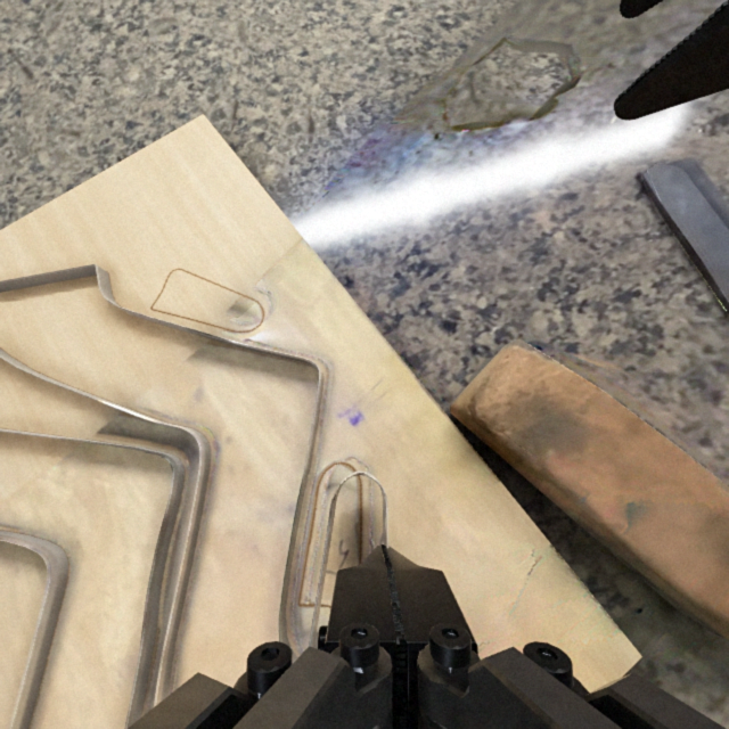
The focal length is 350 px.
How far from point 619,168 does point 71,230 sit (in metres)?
0.306

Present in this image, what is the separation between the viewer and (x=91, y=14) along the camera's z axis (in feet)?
0.813

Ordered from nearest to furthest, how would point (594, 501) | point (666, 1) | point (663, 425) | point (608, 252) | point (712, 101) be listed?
1. point (594, 501)
2. point (663, 425)
3. point (608, 252)
4. point (712, 101)
5. point (666, 1)

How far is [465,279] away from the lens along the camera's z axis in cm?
19.0

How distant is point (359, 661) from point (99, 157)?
28.7cm

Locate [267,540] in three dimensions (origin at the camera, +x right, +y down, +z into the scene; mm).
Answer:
(-40, 72, 145)

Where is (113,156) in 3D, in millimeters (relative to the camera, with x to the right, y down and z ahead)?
(-154, -127, 216)

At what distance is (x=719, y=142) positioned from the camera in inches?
8.18

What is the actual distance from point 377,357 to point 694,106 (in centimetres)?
25.3

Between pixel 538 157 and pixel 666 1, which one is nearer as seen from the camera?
pixel 538 157

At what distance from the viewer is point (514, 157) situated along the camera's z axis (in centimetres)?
20.9

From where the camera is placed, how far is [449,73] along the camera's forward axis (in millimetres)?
226

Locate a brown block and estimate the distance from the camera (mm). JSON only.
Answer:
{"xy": [550, 422], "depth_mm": 139}

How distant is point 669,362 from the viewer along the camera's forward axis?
0.176 metres

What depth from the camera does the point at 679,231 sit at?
19.0 centimetres

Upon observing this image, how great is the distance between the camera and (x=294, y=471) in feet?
0.498

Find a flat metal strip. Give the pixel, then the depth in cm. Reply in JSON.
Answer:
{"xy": [694, 230], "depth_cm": 18.9}

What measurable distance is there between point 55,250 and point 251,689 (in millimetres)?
223

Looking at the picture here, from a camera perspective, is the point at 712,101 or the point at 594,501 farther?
the point at 712,101

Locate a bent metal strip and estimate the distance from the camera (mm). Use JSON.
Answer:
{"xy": [325, 555], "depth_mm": 112}
